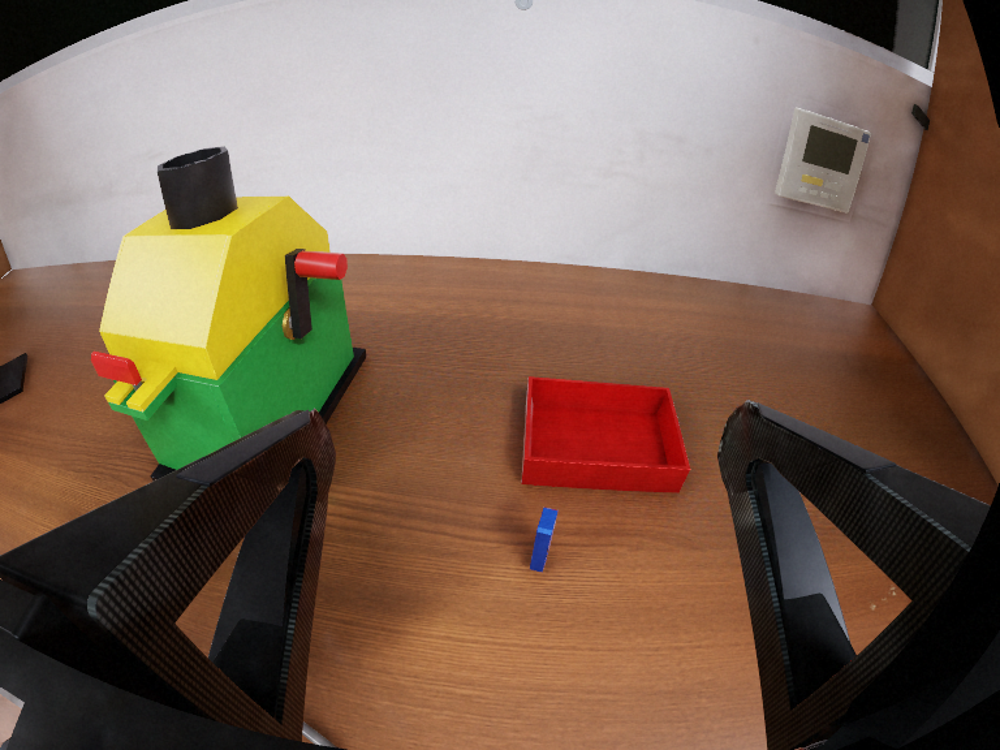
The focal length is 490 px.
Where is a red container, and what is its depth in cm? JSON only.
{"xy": [597, 436], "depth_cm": 38.5}
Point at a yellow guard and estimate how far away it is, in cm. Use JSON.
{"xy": [168, 320], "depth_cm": 24.1}
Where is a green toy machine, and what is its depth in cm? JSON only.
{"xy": [319, 371], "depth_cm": 37.5}
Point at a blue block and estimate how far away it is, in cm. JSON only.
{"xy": [539, 554], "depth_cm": 27.6}
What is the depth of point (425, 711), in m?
0.221
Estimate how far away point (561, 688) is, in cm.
23.5
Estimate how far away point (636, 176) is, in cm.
54.8
